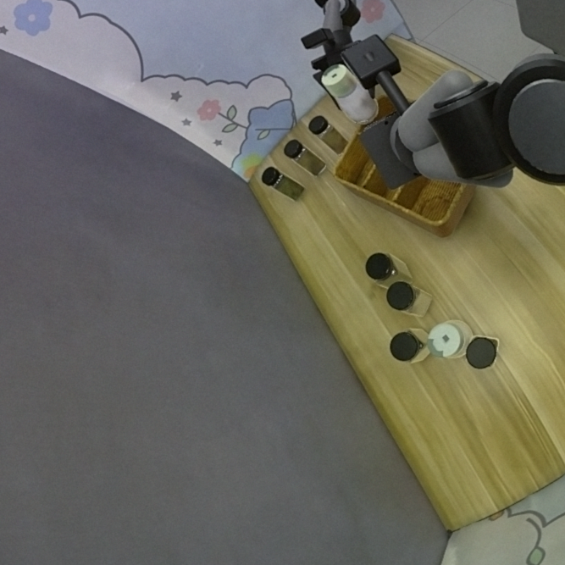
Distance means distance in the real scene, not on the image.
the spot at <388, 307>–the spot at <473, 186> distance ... 0.265 m
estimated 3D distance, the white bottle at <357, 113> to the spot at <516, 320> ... 0.430 m
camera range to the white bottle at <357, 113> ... 0.464 m
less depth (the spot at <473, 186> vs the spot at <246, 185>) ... The spot at <473, 186>
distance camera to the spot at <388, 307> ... 0.548 m
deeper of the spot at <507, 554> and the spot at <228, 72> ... The spot at <228, 72>
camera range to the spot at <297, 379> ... 0.444 m
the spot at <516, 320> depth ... 0.398 m
